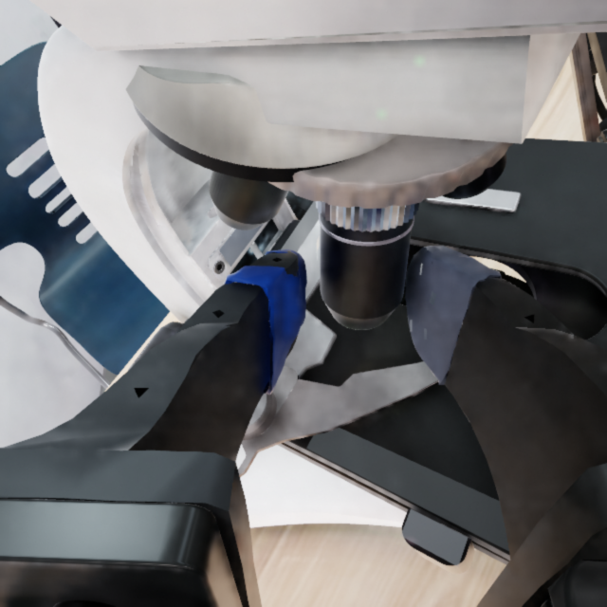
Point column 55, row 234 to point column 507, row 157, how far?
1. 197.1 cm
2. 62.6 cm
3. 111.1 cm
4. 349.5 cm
3
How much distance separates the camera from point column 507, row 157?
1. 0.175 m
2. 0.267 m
1
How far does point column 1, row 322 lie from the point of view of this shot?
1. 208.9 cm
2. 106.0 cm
2
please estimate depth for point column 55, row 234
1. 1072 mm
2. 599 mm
1
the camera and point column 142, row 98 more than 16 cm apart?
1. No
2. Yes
1
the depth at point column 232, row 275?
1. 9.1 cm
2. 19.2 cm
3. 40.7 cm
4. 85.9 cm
1
